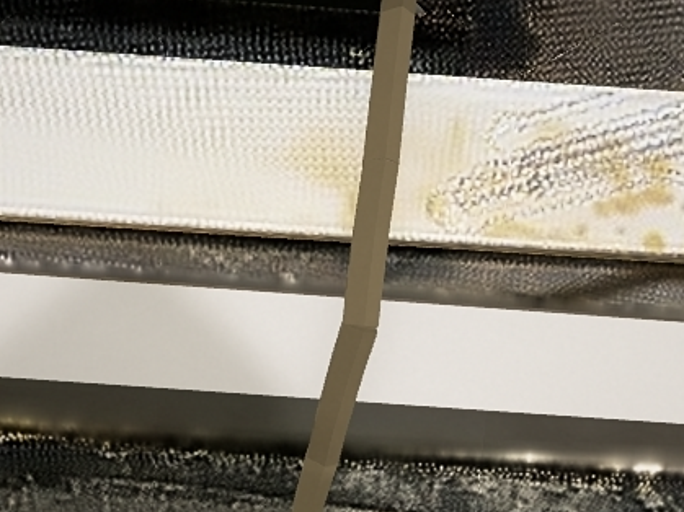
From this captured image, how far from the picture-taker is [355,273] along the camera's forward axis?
0.093m

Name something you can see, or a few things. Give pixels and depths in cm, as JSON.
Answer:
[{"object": "brown cord", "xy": [343, 364], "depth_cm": 9.2}, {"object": "long white strip", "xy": [134, 326], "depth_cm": 10.3}]

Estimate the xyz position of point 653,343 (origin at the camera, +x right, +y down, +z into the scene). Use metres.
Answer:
(0.089, 0.026, 0.122)

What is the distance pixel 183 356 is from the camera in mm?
104

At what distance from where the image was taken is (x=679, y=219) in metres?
0.135

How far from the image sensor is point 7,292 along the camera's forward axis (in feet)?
0.324

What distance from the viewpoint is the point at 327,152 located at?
4.80 inches

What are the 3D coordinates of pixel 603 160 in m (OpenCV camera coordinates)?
(0.077, -0.027, 0.132)

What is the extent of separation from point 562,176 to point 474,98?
0.117 ft

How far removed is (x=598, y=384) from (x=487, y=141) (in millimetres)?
78

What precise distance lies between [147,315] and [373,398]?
69 mm

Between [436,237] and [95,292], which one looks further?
[436,237]

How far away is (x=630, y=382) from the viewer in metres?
0.120

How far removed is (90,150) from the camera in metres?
0.113

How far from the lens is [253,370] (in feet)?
0.349

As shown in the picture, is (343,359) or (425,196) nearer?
(343,359)

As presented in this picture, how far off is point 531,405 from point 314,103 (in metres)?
0.109
